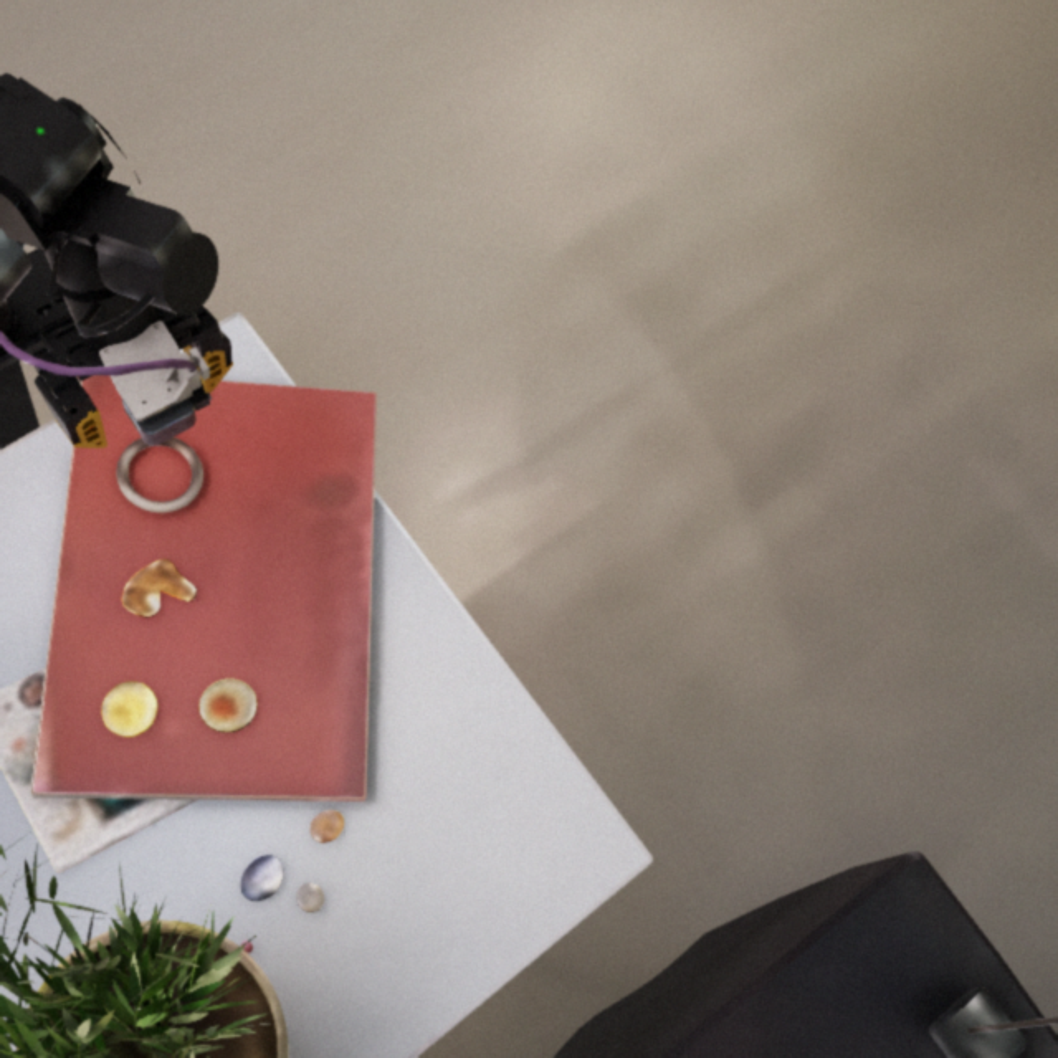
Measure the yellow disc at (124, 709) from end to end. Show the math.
True size ~ 4.4 cm
Edge pixels: (101, 709), (157, 709)
Apparent size = 157 - 101 = 56 px
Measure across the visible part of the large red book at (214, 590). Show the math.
True size ~ 26.1 cm
Edge pixels: (56, 586), (371, 595)
Apparent size = sqrt((371 - 56)**2 + (595 - 586)**2) = 315 px
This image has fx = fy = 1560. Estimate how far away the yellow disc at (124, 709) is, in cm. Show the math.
Depth = focal length * true size / apparent size = 1560 * 4.4 / 56 = 122.6 cm
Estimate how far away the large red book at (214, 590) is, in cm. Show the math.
Depth = focal length * true size / apparent size = 1560 * 26.1 / 315 = 129.3 cm
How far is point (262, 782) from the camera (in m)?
1.26
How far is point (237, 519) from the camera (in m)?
1.34
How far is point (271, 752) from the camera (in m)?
1.27
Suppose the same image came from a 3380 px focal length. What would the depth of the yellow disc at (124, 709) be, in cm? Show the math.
Depth = focal length * true size / apparent size = 3380 * 4.4 / 56 = 265.6 cm
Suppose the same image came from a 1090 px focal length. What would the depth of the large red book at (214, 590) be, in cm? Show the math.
Depth = focal length * true size / apparent size = 1090 * 26.1 / 315 = 90.3 cm
